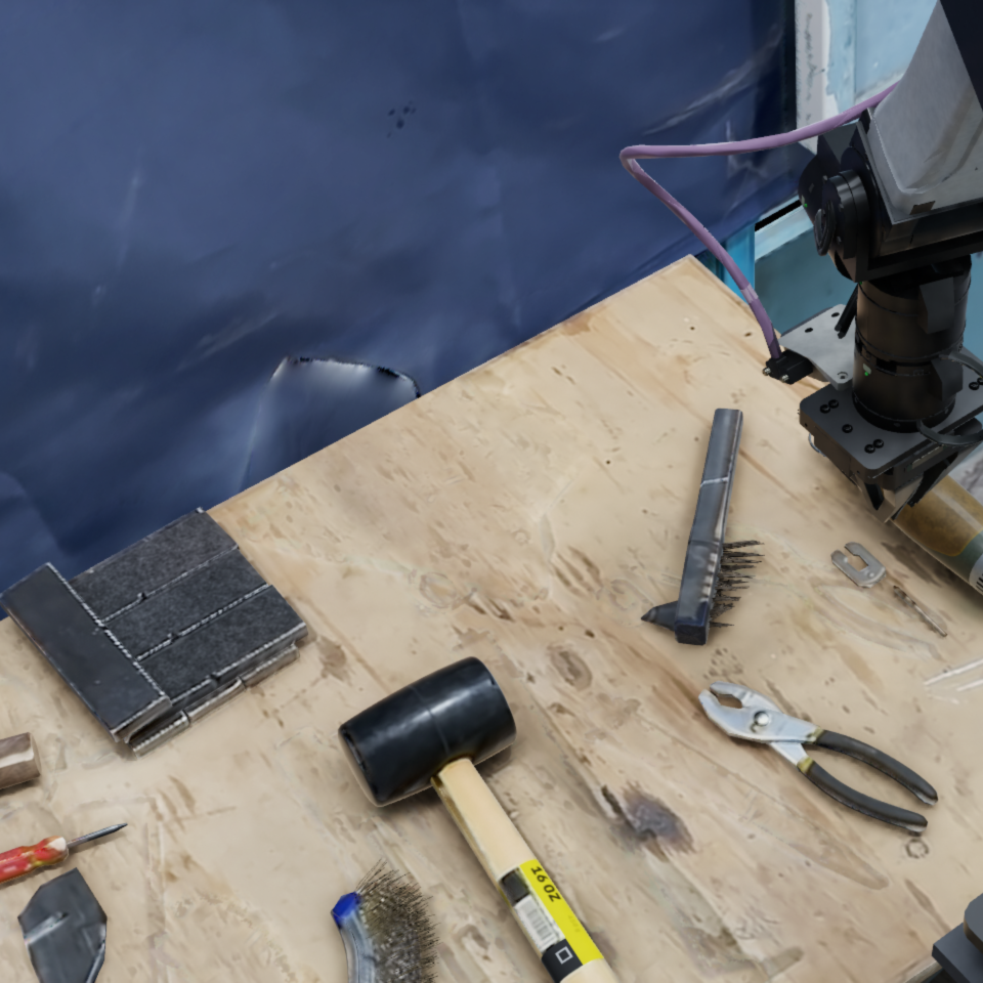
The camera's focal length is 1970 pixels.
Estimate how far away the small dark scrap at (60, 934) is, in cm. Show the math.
True size ≈ 5.0 cm
Edges: (26, 948), (106, 916)
Size in the image = sqrt((106 - 26)^2 + (948 - 916)^2) = 86 px
Depth = focal length * true size / size in the image = 1970 * 5.0 / 86 = 114.5 cm
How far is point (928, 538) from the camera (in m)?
1.264
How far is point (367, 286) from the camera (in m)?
1.398
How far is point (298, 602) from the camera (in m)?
1.329
